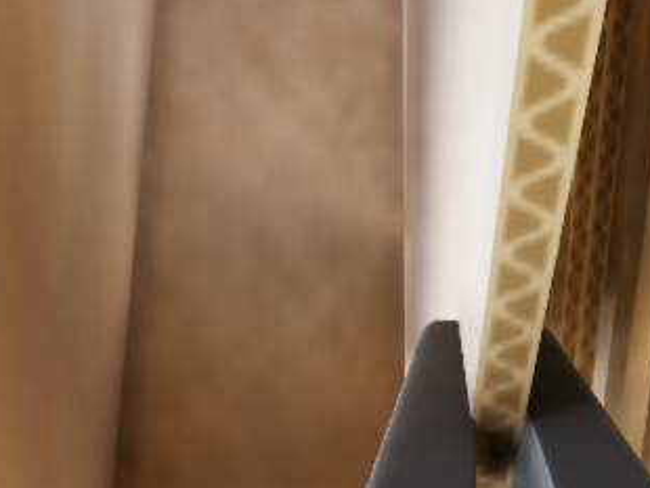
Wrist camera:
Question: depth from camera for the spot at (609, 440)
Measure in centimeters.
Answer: Around 11.7cm.

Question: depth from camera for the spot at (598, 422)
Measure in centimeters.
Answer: Around 12.0cm.

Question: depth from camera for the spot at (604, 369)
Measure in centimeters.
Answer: Around 31.8cm.

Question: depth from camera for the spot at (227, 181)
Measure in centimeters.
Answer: Around 41.6cm.

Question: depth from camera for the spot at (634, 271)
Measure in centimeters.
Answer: Around 29.7cm.

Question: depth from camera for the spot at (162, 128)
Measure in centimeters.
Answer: Around 42.4cm.

